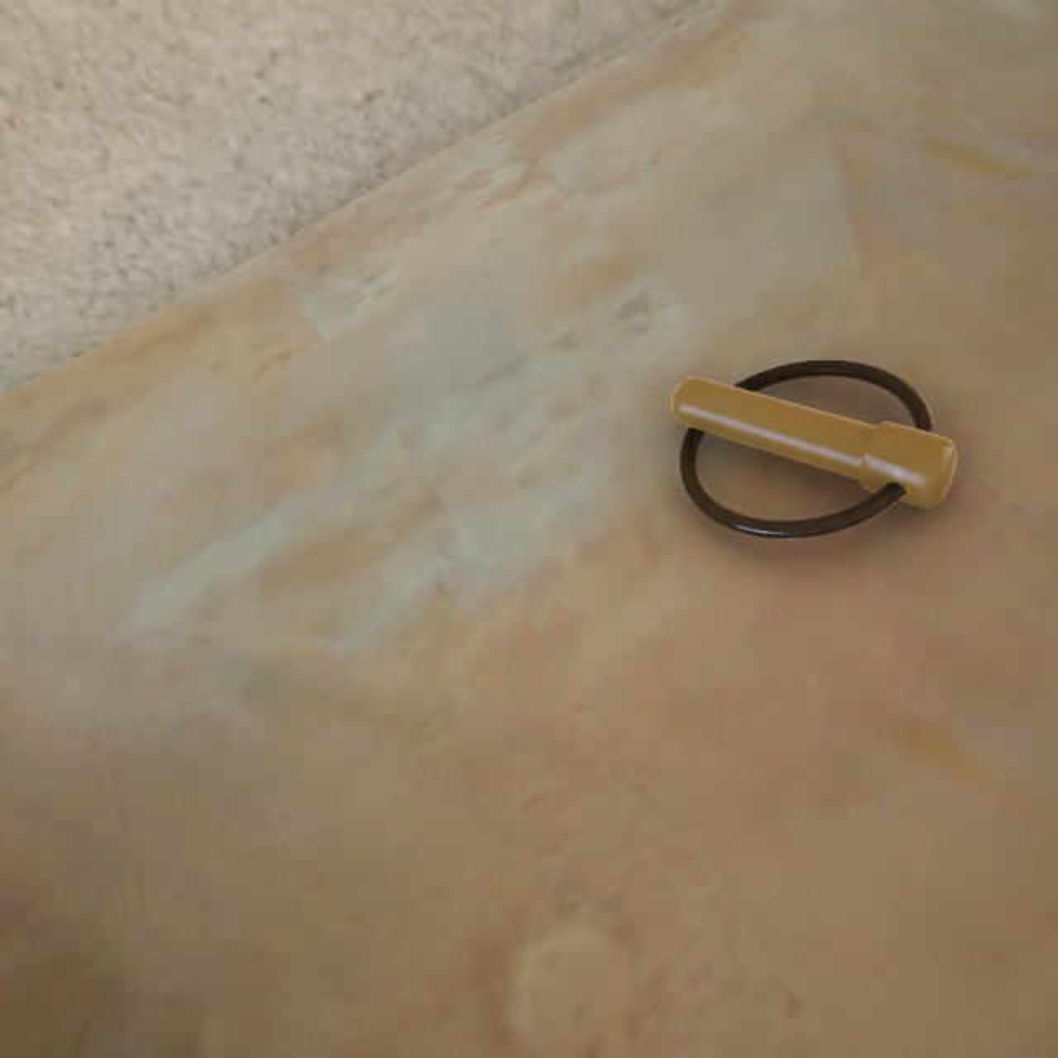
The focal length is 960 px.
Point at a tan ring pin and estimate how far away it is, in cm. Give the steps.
Location: (926, 480)
Edge pixels: (679, 468), (934, 429)
Span in pixels = √((934 − 679)² + (468 − 429)²) = 258 px
Real span ≈ 4.8 cm
Distance = focal length × real span ÷ span in pixels = 960 × 4.8 ÷ 258 = 17.9 cm
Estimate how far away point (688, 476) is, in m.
0.193
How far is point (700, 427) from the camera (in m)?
0.198
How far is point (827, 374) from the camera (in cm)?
20.2
